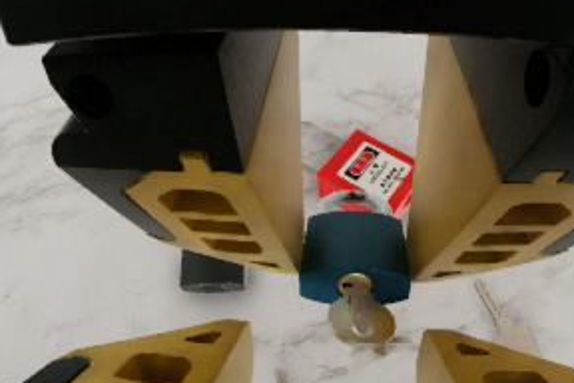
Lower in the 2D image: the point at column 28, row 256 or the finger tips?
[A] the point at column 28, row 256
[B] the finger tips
[B]
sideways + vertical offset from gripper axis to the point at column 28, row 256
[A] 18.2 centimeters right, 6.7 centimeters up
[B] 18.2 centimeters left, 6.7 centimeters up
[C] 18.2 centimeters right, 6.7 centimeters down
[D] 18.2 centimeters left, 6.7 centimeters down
[D]
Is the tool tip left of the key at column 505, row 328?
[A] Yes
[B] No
[A]
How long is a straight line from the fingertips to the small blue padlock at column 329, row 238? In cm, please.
2.3 centimeters
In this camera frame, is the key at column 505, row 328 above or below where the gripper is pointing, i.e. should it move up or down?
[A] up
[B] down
[B]
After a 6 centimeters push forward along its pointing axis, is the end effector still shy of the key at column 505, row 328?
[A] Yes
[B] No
[A]
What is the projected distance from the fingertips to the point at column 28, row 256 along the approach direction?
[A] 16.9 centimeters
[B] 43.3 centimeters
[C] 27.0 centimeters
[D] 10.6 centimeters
[D]
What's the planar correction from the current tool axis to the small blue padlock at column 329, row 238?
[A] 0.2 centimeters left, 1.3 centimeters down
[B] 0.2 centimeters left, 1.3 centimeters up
[B]
